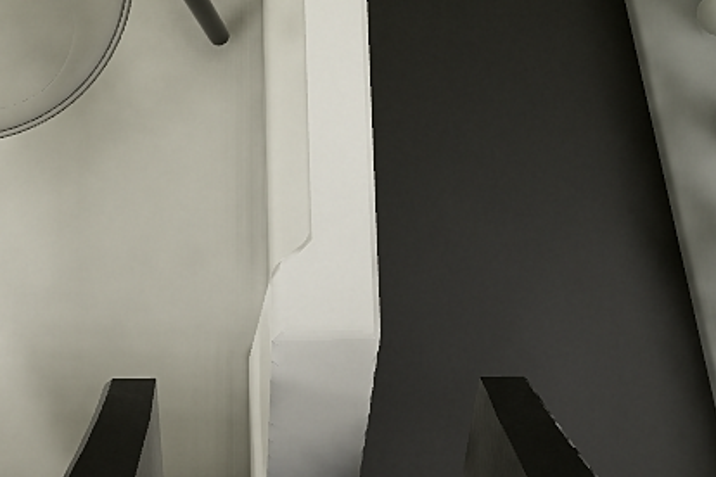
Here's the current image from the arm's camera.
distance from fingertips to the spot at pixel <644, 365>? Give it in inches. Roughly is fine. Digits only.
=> 5
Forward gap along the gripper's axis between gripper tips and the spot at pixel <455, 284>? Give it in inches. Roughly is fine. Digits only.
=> 4
